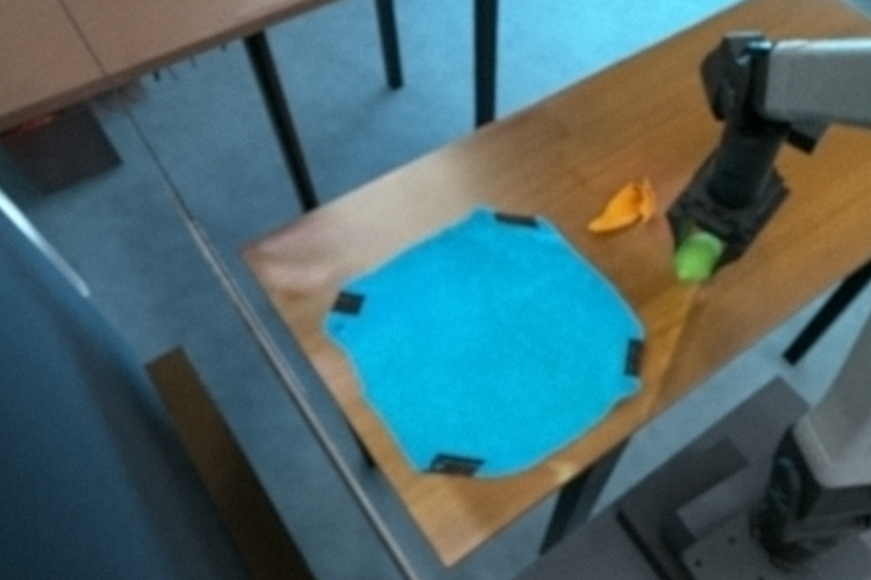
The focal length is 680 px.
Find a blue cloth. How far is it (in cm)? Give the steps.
Position in the image: (550, 344)
Edge pixels: (376, 412), (599, 274)
Size in the image = √((599 − 376)² + (412 − 274)²) = 262 px
Physical size ≈ 31.5 cm
Distance = focal length × physical size ÷ size in the image = 680 × 31.5 ÷ 262 = 81.8 cm
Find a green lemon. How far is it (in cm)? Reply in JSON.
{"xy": [697, 255], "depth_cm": 76.0}
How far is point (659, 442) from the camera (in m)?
1.530
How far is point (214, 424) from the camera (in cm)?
101.4
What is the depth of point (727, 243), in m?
0.705
